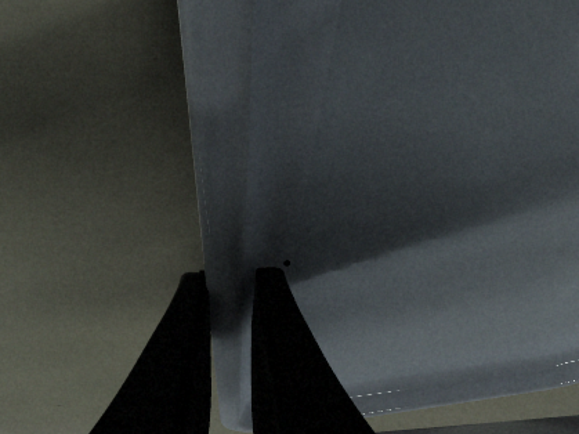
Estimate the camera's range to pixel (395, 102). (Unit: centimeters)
7.8
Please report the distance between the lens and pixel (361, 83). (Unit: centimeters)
7.3
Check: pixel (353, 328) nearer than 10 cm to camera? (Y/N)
N
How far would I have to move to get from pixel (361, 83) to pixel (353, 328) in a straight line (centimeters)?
10.3
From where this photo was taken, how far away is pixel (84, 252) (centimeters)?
14.3
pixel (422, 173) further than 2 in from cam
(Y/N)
Y
